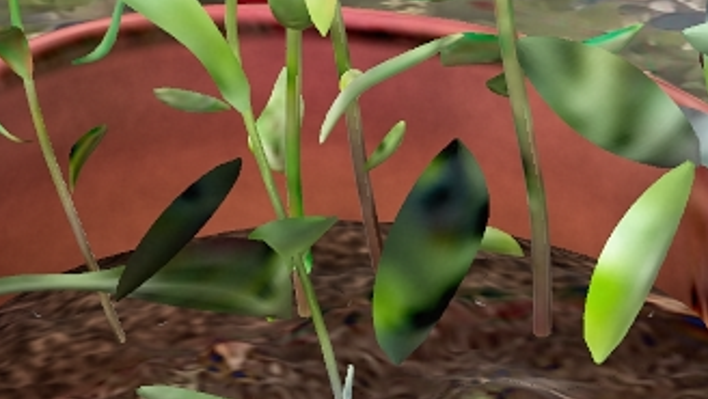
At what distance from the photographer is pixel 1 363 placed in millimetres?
920

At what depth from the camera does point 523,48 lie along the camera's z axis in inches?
17.00

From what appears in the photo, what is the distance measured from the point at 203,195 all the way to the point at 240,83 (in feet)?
0.15

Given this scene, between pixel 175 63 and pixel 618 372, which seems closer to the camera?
pixel 618 372

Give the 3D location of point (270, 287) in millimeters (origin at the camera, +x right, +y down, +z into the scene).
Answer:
(-17, 18, 507)

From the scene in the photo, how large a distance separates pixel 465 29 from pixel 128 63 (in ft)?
0.43

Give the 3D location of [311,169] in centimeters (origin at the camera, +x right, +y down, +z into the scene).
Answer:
(-1.7, -1.2, 100.7)

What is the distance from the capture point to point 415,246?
43.5cm

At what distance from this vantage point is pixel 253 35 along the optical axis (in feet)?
3.23

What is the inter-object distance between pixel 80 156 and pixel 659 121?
412 millimetres

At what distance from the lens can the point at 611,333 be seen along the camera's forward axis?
0.45 m

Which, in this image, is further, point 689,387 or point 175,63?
point 175,63

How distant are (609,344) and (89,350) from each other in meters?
0.50

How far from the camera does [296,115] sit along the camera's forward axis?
724 millimetres

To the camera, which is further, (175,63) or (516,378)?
(175,63)

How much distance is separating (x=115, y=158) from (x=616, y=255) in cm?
55.8

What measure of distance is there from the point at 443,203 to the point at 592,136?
3.3 cm

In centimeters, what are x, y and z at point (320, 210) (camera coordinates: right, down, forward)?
(-1.3, 0.4, 101.5)

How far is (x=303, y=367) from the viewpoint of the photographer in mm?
908

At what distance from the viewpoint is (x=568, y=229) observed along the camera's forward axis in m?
0.98

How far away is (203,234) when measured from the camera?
1.01 meters
